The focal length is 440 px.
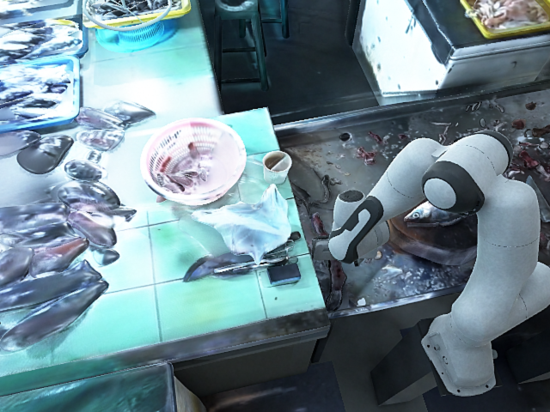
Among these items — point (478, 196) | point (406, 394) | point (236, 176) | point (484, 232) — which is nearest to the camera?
point (478, 196)

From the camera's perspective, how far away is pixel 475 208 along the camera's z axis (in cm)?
85.5

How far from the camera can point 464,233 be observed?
144.2 centimetres

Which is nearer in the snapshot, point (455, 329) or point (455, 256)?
point (455, 329)

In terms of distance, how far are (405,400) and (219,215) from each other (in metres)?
1.249

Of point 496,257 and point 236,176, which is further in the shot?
point 236,176

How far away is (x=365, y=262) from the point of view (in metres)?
1.491

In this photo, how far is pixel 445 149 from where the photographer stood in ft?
3.076

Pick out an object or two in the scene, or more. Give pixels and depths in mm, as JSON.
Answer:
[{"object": "pink plastic basket", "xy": [208, 140], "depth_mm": 1491}, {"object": "white cup", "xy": [278, 167], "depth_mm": 1460}, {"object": "white plastic bag", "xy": [236, 227], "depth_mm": 1248}, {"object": "dark rectangular block", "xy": [284, 275], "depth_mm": 1262}]

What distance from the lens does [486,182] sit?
85.0 cm

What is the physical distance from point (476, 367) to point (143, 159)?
3.640 ft

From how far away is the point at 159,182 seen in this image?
1.409 m

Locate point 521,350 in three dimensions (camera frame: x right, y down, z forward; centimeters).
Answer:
(106.3, 62.6, 195.3)

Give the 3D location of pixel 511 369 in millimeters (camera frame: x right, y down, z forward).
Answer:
(1070, 742, 2043)

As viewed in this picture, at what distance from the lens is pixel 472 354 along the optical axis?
3.836 feet

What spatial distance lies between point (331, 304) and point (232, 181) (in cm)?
49.0

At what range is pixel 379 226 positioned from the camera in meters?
1.213

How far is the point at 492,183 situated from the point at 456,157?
8.4cm
